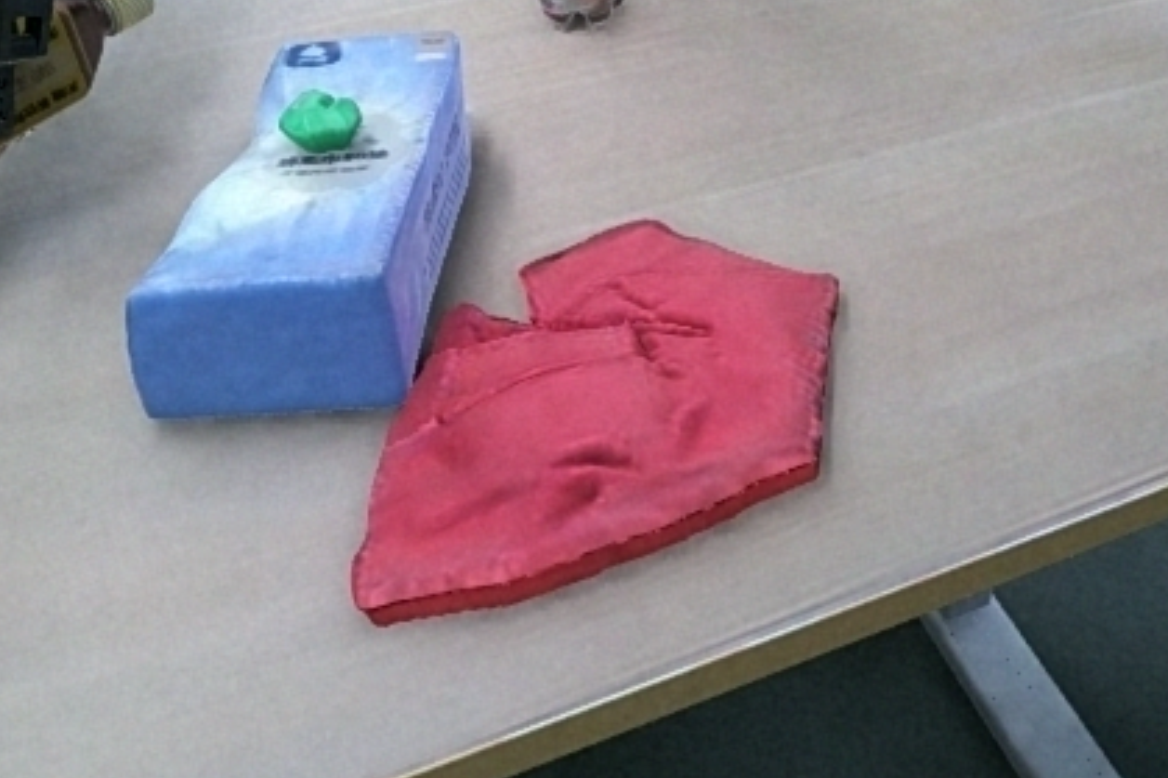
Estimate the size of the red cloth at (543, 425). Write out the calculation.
Actual size ≈ 22.4 cm
Edges: (371, 493), (836, 310)
Size in the image = √((836 - 371)² + (493 - 310)²) = 500 px
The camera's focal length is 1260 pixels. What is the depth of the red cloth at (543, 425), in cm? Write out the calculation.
Distance from the camera = focal length × actual size / size in the image = 1260 × 22.4 / 500 = 56.4 cm
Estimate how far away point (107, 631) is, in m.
0.479
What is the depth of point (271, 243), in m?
0.536
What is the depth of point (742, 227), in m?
0.673
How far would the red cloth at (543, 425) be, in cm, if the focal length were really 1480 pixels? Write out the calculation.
Distance from the camera = focal length × actual size / size in the image = 1480 × 22.4 / 500 = 66.3 cm
